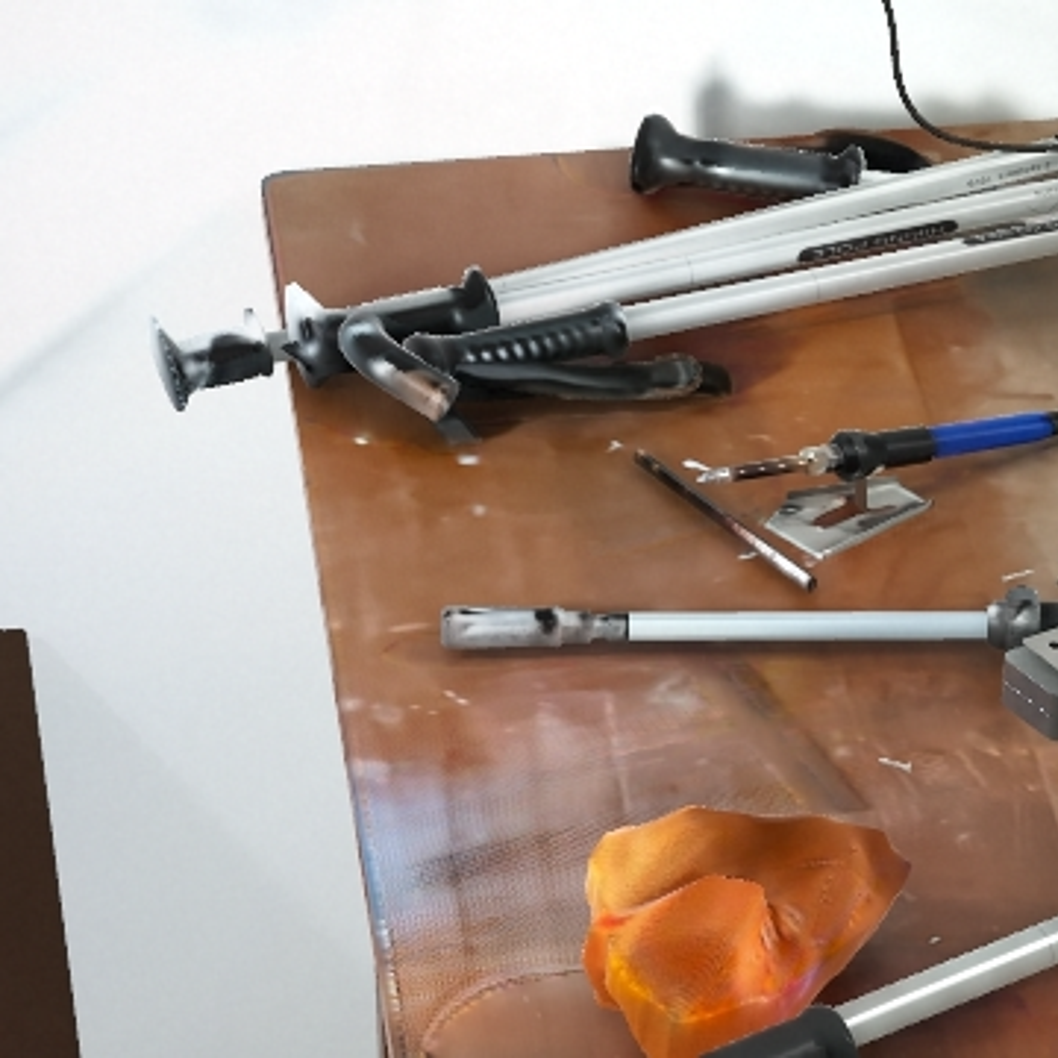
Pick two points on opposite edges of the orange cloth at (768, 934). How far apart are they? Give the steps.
Real size ~ 12.0 cm
Opposite edges: (588, 927), (869, 939)
Apparent size = sqrt((869 - 588)**2 + (939 - 927)**2) = 281 px
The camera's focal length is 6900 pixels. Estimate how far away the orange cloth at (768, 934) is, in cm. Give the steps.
Depth = focal length * real size / apparent size = 6900 * 12.0 / 281 = 294.7 cm
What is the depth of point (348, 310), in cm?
334.7
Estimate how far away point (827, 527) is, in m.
3.24
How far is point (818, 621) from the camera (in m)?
3.14
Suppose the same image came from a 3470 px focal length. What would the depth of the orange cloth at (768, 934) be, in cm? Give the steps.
Depth = focal length * real size / apparent size = 3470 * 12.0 / 281 = 148.2 cm
